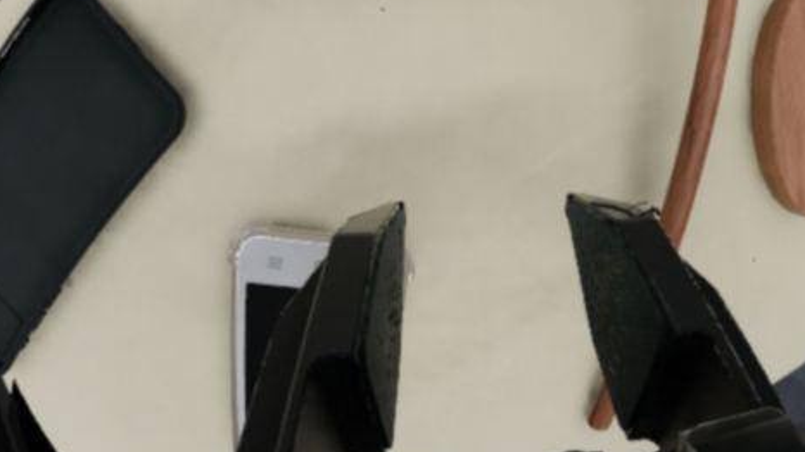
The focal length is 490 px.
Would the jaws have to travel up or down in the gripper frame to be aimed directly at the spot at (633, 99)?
Down.
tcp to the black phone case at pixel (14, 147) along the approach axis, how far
Approximately 26 millimeters.
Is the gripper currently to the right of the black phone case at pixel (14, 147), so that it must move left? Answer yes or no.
Yes.
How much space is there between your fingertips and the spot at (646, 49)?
Approximately 131 millimeters.
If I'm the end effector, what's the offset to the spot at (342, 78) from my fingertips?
44 millimeters to the left; 9 millimeters up; 67 millimeters forward.
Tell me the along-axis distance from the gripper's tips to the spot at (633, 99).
Approximately 95 millimeters.
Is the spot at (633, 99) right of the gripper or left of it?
Right.
